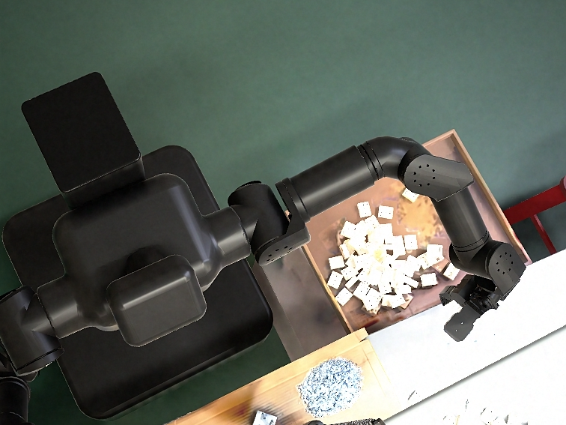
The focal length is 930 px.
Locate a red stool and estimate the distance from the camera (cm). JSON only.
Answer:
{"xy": [543, 200], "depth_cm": 274.5}

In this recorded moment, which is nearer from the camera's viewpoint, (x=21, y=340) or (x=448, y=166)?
(x=21, y=340)

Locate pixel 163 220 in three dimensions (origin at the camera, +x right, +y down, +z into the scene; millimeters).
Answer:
(-210, 15, 1647)

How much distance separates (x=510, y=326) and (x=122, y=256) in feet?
3.309

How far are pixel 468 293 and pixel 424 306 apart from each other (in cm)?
33.1

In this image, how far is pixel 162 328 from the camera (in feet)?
5.073

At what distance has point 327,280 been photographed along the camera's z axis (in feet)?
7.531

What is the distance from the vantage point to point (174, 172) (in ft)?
8.663

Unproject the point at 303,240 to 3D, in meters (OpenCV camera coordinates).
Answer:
(0.038, 0.052, 1.716)

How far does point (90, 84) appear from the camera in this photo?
5.296ft

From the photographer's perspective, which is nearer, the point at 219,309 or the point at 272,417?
the point at 272,417

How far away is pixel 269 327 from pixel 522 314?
0.706 m

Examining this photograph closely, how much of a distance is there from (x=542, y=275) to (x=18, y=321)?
124.2cm

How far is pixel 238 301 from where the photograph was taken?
256.9 cm

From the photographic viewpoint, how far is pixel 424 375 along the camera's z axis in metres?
2.146

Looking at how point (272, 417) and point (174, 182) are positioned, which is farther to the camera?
point (272, 417)

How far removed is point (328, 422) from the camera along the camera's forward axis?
2.093 meters

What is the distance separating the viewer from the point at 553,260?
224.1 centimetres
